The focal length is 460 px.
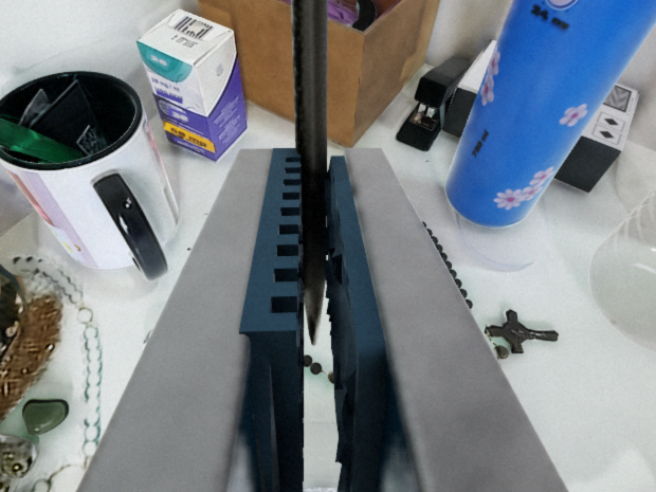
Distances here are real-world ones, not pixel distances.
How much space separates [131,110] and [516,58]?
230 millimetres

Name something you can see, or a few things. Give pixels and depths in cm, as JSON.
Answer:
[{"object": "blue water bottle", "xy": [568, 41], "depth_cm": 22.5}, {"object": "black bead rosary", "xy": [516, 331], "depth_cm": 30.2}, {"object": "white mug", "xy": [130, 185], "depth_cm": 26.7}]

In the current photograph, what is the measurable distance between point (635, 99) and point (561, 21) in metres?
0.21

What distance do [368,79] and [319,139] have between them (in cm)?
31.4

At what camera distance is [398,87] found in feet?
1.41

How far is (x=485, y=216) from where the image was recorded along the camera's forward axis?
0.34 metres

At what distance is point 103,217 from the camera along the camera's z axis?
270 mm

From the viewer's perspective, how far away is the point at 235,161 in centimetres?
6.2

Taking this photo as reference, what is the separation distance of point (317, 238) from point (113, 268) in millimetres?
282

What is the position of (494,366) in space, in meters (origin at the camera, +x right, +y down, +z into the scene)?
(0.011, 0.008, 0.029)

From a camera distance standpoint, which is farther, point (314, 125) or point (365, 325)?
point (314, 125)

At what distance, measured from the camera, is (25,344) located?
273 millimetres

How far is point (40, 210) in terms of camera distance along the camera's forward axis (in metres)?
0.27

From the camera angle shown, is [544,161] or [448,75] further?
[448,75]

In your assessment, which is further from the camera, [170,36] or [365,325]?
[170,36]

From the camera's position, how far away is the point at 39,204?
262mm

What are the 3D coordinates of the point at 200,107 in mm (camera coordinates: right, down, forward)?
(-92, -100, 330)

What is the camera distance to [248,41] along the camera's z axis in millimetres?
369
